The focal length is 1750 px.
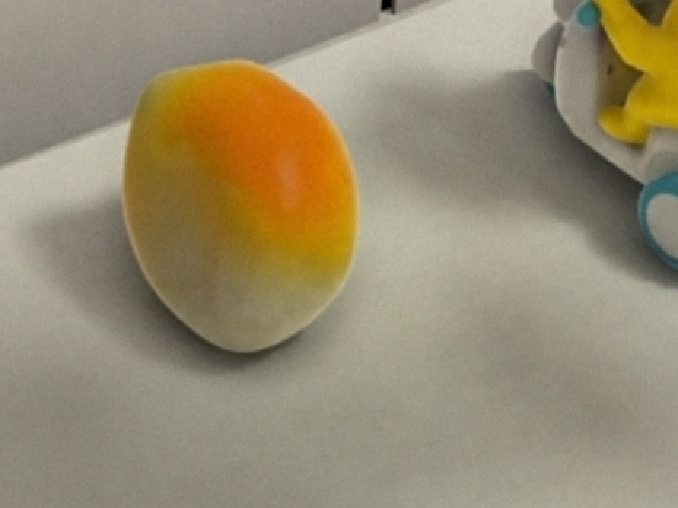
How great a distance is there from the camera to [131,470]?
37.8cm

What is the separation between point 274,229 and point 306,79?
11.2 centimetres

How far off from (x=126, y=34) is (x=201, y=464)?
13.0cm

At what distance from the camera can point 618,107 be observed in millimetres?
443

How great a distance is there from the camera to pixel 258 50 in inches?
19.20

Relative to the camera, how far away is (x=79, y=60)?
45.1 centimetres

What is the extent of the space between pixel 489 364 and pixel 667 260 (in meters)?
0.058

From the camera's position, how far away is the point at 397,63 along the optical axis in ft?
1.607

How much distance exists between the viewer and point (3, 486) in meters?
0.374

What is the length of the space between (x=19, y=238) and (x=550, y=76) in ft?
0.479

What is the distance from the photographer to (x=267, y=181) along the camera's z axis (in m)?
0.381

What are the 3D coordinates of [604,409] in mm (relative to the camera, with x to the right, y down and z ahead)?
(61, 35, 397)

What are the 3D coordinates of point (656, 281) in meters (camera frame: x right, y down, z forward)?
(0.078, 0.007, 0.429)

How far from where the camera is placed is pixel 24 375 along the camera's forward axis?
0.398 m

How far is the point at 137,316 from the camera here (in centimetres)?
41.3

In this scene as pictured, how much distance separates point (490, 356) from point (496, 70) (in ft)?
0.364

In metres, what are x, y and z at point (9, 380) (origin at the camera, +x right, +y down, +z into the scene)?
(-0.075, 0.029, 0.397)
